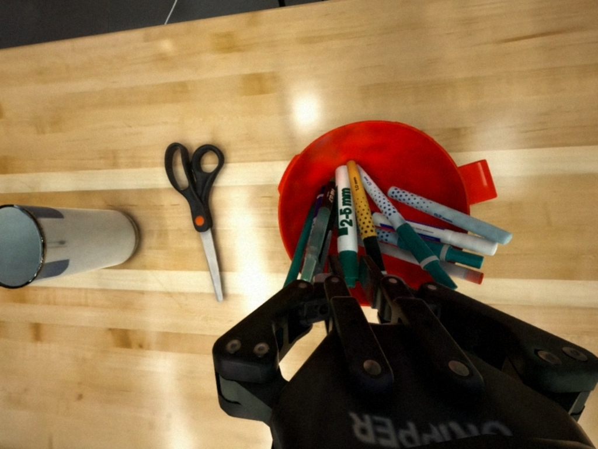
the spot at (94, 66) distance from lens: 28.1 cm
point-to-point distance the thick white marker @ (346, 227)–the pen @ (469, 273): 8.9 cm
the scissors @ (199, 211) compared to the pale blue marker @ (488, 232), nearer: The pale blue marker
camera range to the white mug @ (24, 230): 21.7 cm
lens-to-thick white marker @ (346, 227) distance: 18.6 cm
